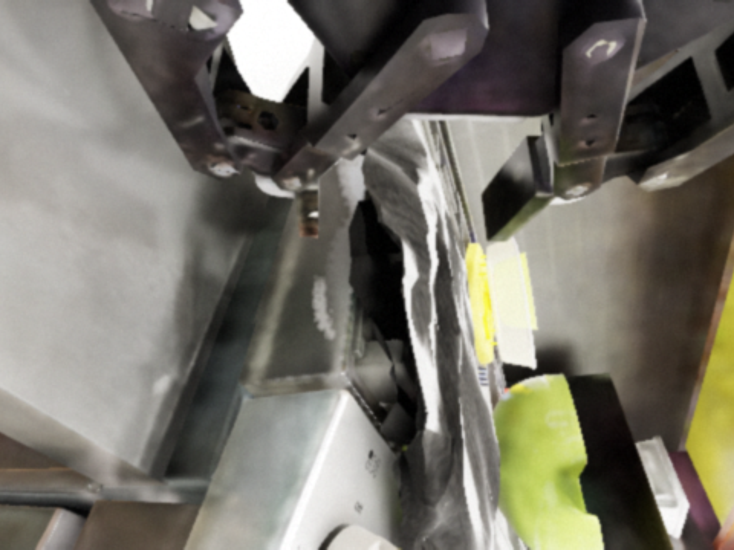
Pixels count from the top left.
pixel column 731, row 77 vs pixel column 51, row 266 nearer: Pixel column 731, row 77.
the plastic container @ column 513, row 350 or the black cloth @ column 441, row 335 in front: The black cloth.
est. distance the plastic container @ column 513, row 350 to the black cloth @ column 441, row 335: 13.9 inches.
pixel column 147, row 456 range from camera: 6.6 inches.
pixel column 731, row 77 to pixel column 147, row 456 straight line: 8.6 inches.
